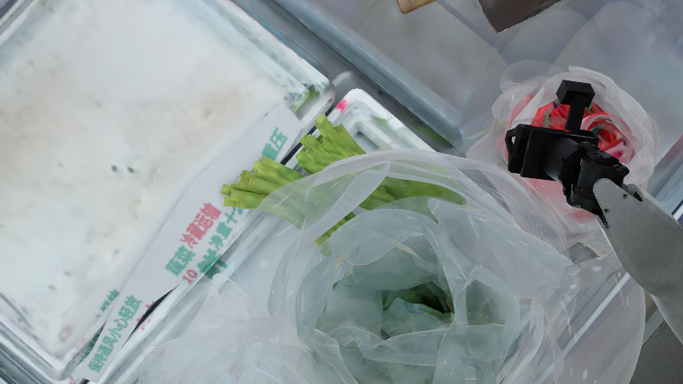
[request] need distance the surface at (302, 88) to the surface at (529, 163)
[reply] 0.46 m.
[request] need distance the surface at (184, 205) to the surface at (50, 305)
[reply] 0.24 m.
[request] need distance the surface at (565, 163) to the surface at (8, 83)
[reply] 0.90 m.
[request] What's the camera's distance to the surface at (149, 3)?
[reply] 3.78 m.
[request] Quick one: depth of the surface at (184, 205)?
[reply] 3.65 m.
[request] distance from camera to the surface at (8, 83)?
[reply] 3.75 m.
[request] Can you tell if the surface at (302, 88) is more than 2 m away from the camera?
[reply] Yes.
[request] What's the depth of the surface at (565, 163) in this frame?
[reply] 3.33 m.
